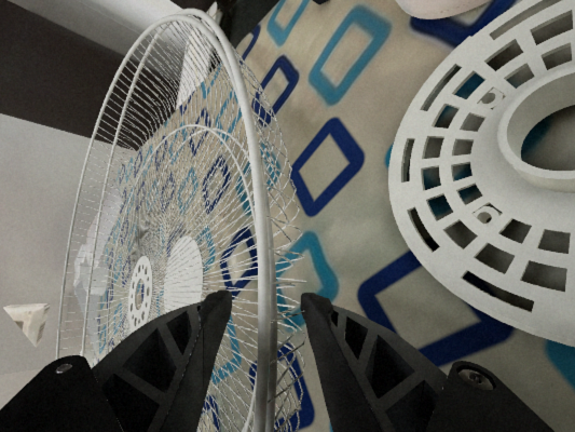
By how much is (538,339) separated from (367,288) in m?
0.061

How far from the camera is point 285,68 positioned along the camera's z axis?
0.716ft

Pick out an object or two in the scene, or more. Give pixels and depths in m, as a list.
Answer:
- white wire fan grilles (187, 289): 0.277 m

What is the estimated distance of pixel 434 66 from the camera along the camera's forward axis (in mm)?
134

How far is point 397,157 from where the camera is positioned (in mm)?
123

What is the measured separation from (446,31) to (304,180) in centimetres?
10.0

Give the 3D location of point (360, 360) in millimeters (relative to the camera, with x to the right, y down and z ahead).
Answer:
(17, 34, 67)

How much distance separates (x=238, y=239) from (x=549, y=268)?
182mm

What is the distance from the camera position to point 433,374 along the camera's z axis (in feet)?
0.213

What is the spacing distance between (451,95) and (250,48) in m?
0.214

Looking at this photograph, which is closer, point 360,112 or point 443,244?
point 443,244

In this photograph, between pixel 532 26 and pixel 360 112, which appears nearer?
pixel 532 26

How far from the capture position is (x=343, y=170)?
0.531ft

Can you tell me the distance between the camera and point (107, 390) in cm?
5.6

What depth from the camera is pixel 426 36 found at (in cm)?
13.9

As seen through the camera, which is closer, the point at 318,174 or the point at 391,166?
the point at 391,166

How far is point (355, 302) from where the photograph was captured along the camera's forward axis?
14.3cm

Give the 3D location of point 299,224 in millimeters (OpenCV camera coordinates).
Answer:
(7, 5, 181)
